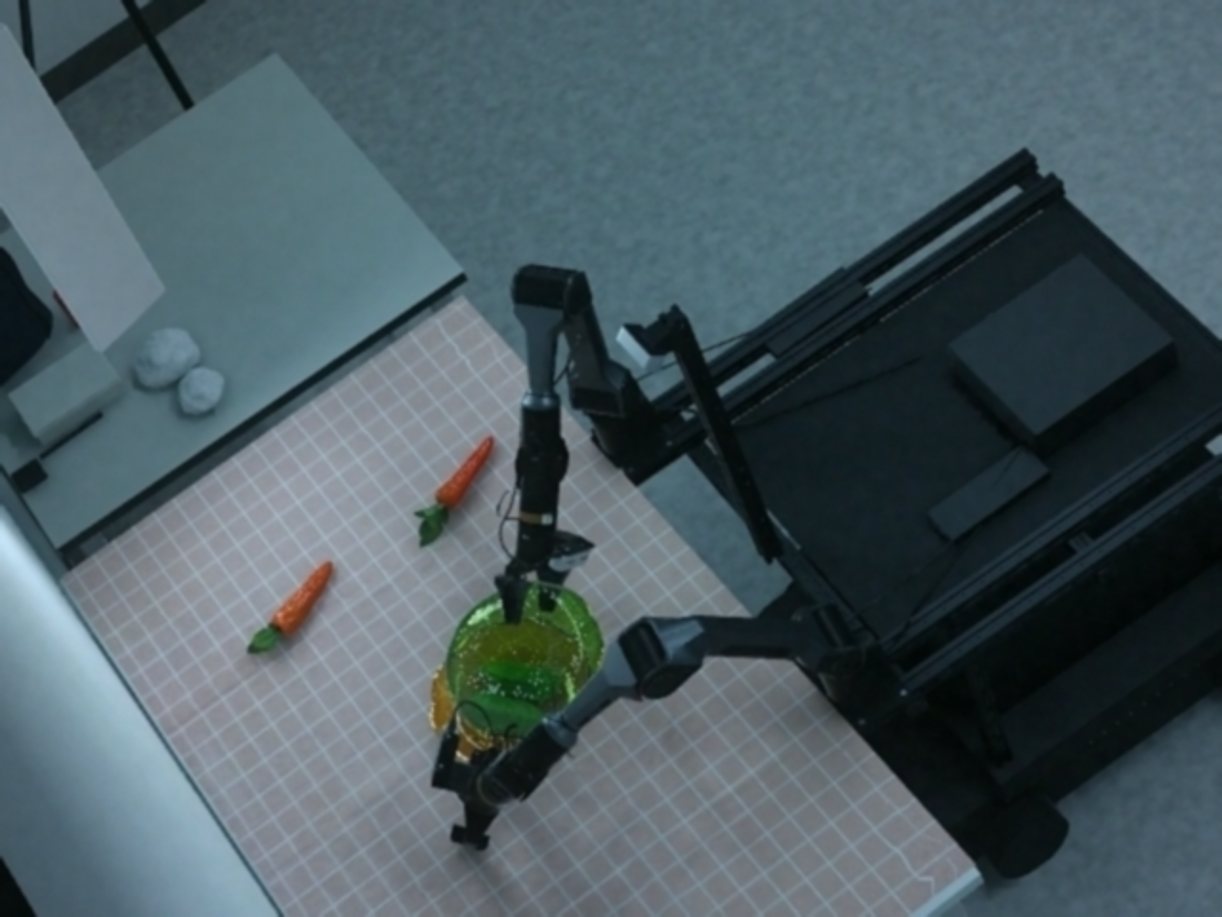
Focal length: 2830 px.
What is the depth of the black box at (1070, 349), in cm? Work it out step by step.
Real size: about 27.0 cm
Opposite edges: (989, 406), (1137, 303)
Apparent size = sqrt((1137 - 989)^2 + (406 - 303)^2) = 180 px
Distance = focal length * real size / apparent size = 2830 * 27.0 / 180 = 424.5 cm
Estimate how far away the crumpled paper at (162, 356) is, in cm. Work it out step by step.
Real size: about 11.1 cm
Opposite edges: (137, 376), (190, 336)
Apparent size = sqrt((190 - 137)^2 + (376 - 336)^2) = 66 px
Distance = focal length * real size / apparent size = 2830 * 11.1 / 66 = 476.0 cm
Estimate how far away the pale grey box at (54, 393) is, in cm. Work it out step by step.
Real size: about 17.0 cm
Opposite edges: (21, 416), (106, 359)
Apparent size = sqrt((106 - 21)^2 + (416 - 359)^2) = 102 px
Distance = focal length * real size / apparent size = 2830 * 17.0 / 102 = 471.7 cm
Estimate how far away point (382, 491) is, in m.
4.48
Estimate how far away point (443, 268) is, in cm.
472.1
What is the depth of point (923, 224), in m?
4.51
